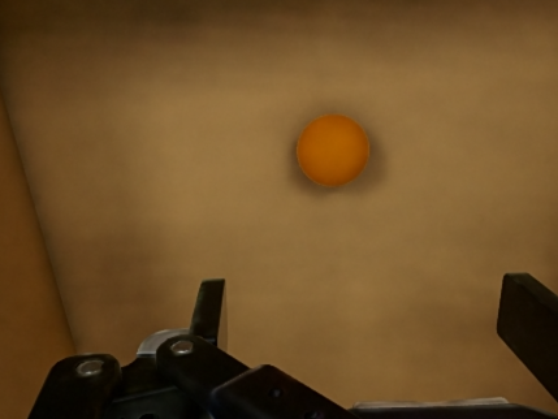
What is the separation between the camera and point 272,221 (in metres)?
0.320

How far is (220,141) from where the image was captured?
302 mm

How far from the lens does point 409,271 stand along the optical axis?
0.334 meters

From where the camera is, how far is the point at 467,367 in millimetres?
361

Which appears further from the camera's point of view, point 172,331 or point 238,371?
point 172,331

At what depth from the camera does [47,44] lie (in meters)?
0.282

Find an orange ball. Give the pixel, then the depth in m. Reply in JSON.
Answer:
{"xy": [347, 145], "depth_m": 0.265}

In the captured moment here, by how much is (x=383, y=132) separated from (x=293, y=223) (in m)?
0.078

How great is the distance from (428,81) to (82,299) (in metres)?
0.258

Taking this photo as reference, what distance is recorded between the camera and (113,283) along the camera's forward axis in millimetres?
334

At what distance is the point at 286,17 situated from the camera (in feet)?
0.915

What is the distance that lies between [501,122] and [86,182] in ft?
0.821

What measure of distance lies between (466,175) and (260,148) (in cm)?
12.6

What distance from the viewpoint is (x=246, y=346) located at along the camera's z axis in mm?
353

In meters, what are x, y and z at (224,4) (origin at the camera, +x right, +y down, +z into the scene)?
(-0.029, -0.110, 0.276)

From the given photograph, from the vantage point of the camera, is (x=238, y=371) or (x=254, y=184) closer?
(x=238, y=371)

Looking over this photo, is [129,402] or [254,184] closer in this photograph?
[129,402]

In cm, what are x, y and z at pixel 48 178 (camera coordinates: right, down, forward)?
(-14.0, -1.8, 30.9)
